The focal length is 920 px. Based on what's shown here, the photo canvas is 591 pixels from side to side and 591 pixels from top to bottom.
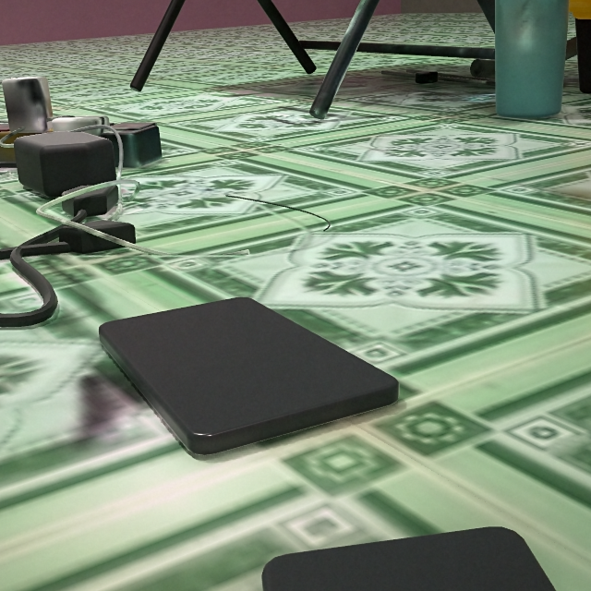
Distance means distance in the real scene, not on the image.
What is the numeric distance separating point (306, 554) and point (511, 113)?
0.926 m

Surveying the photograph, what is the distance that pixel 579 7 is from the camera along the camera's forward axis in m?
1.231

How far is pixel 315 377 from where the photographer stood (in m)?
0.387

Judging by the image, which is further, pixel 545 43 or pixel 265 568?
pixel 545 43

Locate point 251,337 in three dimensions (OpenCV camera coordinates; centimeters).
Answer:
(-2.1, 2.0, 43.5)

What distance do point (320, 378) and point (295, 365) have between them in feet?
0.061

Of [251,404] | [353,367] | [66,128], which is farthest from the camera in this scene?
[66,128]

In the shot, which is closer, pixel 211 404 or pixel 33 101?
pixel 211 404

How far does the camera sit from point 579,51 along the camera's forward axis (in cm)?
128.0

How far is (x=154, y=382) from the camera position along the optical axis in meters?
0.391

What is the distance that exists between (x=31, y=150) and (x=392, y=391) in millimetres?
538

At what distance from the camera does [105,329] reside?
457mm

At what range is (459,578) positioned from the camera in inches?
9.94

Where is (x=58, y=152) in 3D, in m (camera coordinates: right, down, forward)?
(-0.204, -0.123, 0.791)

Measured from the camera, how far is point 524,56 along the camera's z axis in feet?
3.528

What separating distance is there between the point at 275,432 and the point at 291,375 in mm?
41

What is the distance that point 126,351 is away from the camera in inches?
16.81
